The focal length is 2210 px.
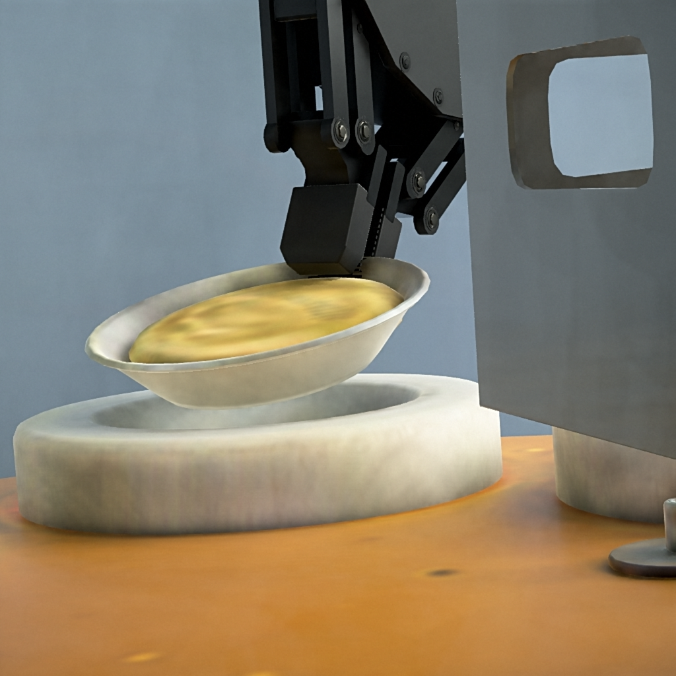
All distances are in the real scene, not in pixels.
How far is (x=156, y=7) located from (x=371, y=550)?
2.497ft

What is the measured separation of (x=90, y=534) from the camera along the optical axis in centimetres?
43.5

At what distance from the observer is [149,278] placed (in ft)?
3.79

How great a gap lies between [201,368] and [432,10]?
4.77 inches

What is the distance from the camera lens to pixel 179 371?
443 millimetres

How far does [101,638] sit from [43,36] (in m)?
0.89

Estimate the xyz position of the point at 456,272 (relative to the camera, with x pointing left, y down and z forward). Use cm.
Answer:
(-5.3, -3.0, 99.5)

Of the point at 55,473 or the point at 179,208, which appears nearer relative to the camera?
the point at 55,473

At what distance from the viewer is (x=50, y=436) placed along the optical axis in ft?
1.47

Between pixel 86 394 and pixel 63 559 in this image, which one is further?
pixel 86 394

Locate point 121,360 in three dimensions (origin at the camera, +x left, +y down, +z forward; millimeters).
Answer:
(47, 5, 476)

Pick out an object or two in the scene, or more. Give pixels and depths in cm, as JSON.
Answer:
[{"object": "tart", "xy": [176, 333], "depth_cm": 47.3}]

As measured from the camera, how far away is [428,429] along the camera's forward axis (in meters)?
0.44

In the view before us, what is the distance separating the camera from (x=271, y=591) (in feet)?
1.21

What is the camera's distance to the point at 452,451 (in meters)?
0.44

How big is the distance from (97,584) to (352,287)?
0.12 metres

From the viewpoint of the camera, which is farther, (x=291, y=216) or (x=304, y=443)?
(x=291, y=216)

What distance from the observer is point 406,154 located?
52.6 cm
